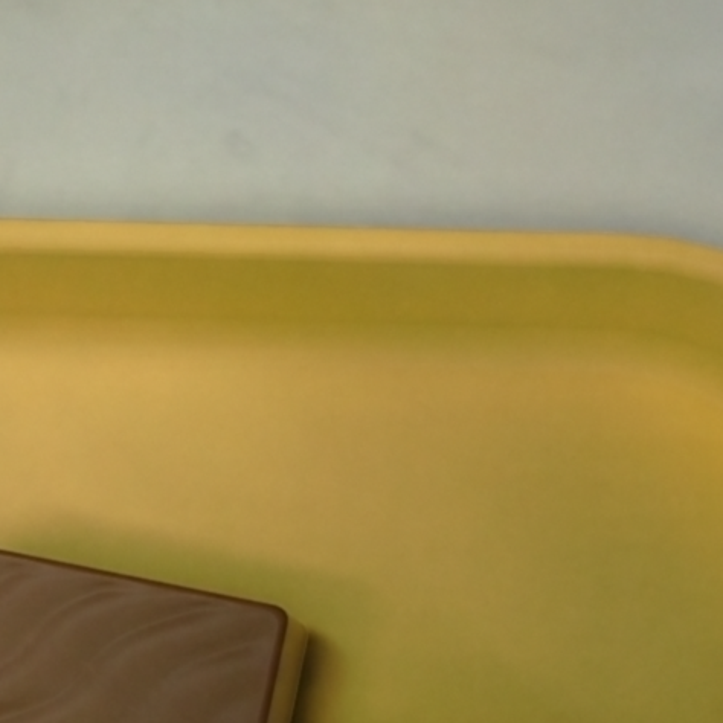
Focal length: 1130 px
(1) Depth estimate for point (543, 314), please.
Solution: 0.122 m
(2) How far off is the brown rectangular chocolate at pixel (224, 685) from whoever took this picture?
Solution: 0.102 m
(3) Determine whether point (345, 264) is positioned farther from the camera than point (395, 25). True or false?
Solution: false
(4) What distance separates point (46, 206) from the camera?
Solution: 0.137 m
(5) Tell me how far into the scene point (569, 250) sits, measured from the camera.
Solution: 0.115 m
